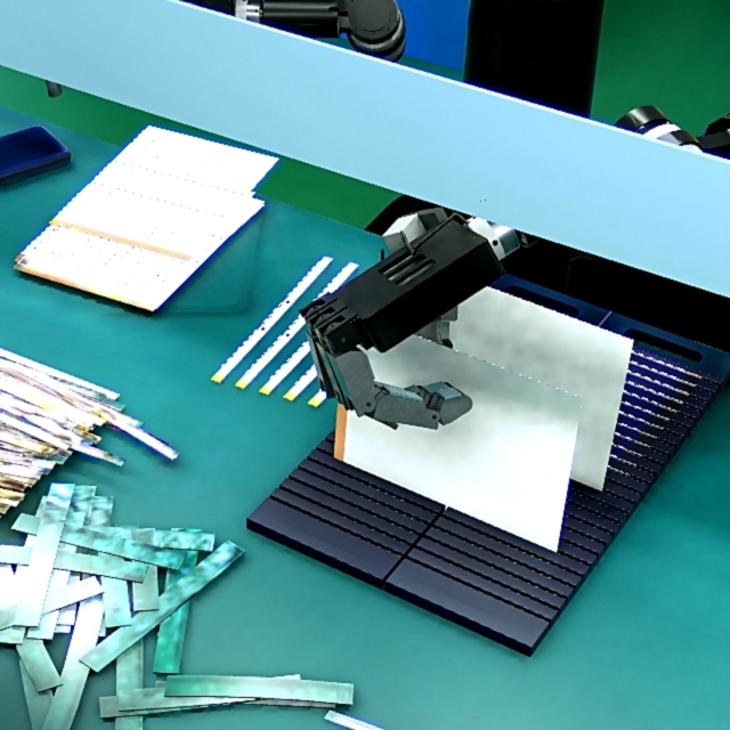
Which is further off, the white strip at 253,370 or the point at 533,57?
The point at 533,57
Which of the point at 200,259 and the point at 58,37 is at the greater distance from the camera?
The point at 200,259
How far from the camera would you say the point at 665,590 is, in cm? Round it.
151 centimetres
As seen in the photo, which lies farther from the camera: the point at 440,183 or the point at 192,529?
The point at 192,529
Give me the range from the camera to the point at 342,599. [cm] Round it.
149 centimetres
Work out how far the point at 192,529 is from the white strip at 253,370. [cm] Round it.
24 centimetres
